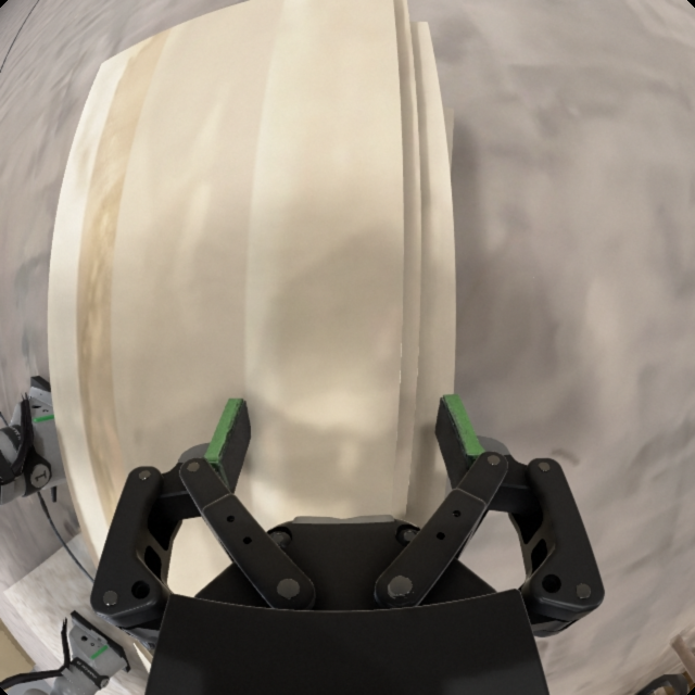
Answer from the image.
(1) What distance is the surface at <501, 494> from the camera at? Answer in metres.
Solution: 0.101 m
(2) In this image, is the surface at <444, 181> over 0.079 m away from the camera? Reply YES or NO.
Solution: YES
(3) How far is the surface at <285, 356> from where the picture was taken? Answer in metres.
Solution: 0.146 m
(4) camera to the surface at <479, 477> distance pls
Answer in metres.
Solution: 0.098 m
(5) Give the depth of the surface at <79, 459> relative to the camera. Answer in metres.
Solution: 0.177 m
